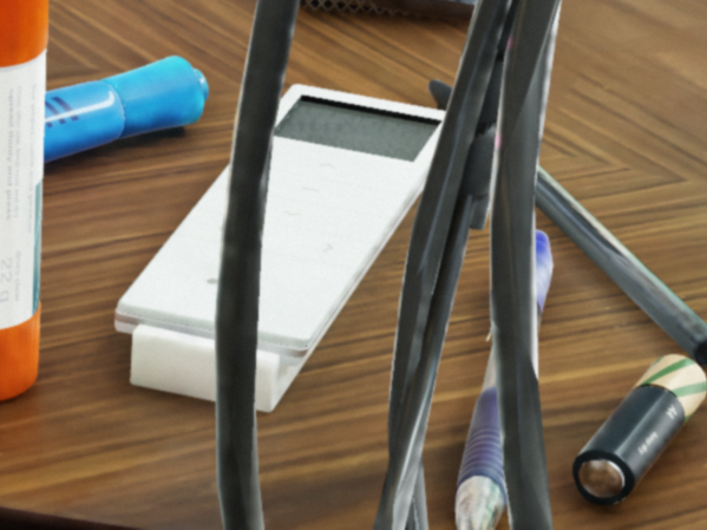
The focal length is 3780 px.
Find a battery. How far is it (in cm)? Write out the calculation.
Location: (639, 433)
Edges: (615, 409), (664, 450)
Size in pixels = √((664 − 615)² + (450 − 409)²) = 64 px
Physical size ≈ 1.4 cm
Distance from the camera = focal length × physical size ÷ size in pixels = 3780 × 1.4 ÷ 64 = 82.7 cm
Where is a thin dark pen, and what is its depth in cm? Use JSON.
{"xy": [609, 255], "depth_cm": 88.0}
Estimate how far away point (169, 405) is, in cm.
81.7
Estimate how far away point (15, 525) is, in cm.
77.6
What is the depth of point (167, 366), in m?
0.819
